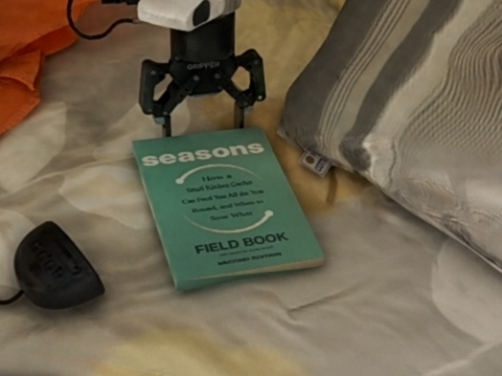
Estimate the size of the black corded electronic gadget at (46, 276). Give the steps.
Physical size ≈ 7.0 cm
Endpoints: (24, 293), (81, 252)
Apparent size = sqrt((81 - 24)^2 + (293 - 252)^2) = 70 px
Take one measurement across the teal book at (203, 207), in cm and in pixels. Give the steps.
Physical size ≈ 16.4 cm
Endpoints: (153, 216), (292, 192)
Apparent size = sqrt((292 - 153)^2 + (216 - 192)^2) = 141 px
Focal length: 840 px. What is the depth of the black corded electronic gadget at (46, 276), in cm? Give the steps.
Depth = focal length * physical size / apparent size = 840 * 7.0 / 70 = 84.0 cm
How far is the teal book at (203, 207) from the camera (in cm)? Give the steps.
Depth = focal length * physical size / apparent size = 840 * 16.4 / 141 = 97.7 cm
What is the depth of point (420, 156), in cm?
91.5
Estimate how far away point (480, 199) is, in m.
0.846
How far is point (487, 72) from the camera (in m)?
0.892
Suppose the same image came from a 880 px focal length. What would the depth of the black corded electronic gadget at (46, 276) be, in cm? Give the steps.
Depth = focal length * physical size / apparent size = 880 * 7.0 / 70 = 88.0 cm
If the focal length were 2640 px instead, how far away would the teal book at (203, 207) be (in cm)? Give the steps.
Depth = focal length * physical size / apparent size = 2640 * 16.4 / 141 = 307.1 cm
